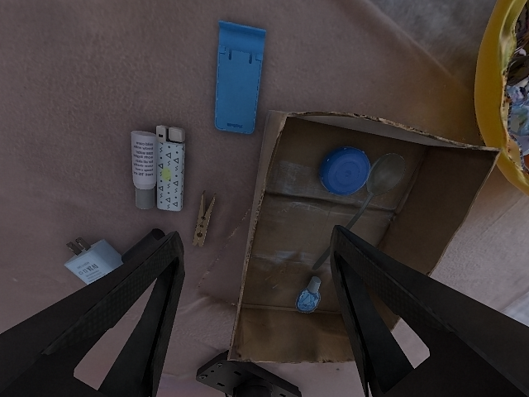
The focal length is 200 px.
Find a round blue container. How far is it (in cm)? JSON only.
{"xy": [345, 161], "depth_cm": 19.5}
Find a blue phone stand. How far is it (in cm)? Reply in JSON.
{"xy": [243, 55], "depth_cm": 16.5}
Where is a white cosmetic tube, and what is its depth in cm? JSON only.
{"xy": [141, 160], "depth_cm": 17.8}
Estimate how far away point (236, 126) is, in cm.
18.7
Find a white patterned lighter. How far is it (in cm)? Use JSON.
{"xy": [173, 148], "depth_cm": 18.3}
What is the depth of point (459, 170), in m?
0.176
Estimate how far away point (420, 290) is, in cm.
5.2
